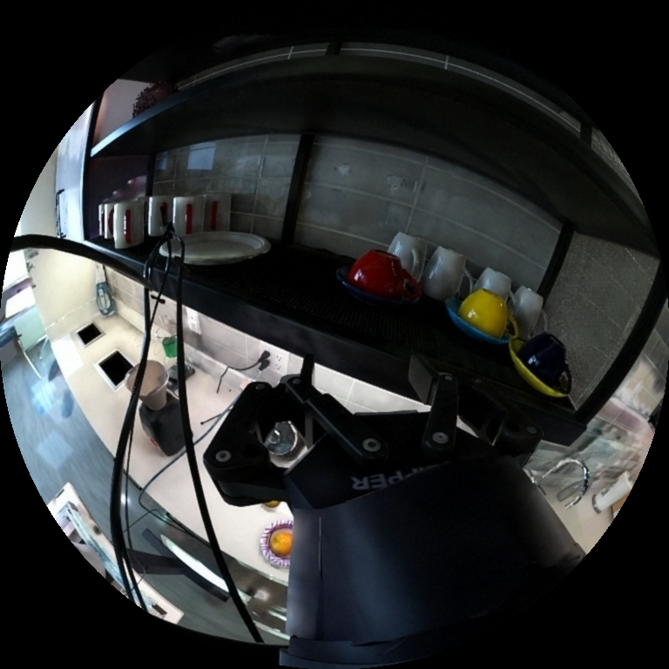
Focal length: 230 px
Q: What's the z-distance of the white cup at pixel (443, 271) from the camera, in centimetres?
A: 39.8
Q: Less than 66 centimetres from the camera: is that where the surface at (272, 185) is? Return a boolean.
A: True
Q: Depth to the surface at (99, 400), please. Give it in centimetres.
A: 61.8
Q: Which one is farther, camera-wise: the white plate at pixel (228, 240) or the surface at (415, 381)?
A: white plate at pixel (228, 240)
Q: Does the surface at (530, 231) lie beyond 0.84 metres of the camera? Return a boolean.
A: False
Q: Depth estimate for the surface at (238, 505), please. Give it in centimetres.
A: 6.7
